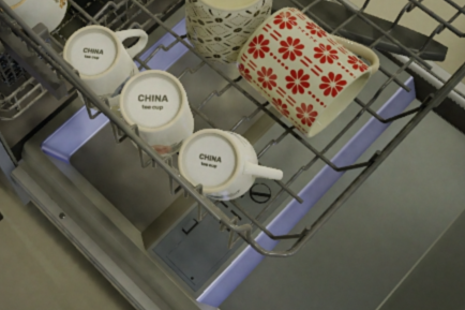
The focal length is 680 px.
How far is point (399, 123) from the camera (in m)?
1.01
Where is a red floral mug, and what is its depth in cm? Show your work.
Position in the image: (304, 78)
Endpoints: (269, 102), (332, 35)
Span in the image = sqrt((332 - 269)^2 + (102 - 35)^2) = 92 px
Physical span ≈ 8.0 cm
Distance from the camera = focal length * physical span / span in the image = 680 * 8.0 / 92 = 59.1 cm
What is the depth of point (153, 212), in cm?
96.6
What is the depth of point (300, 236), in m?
0.54
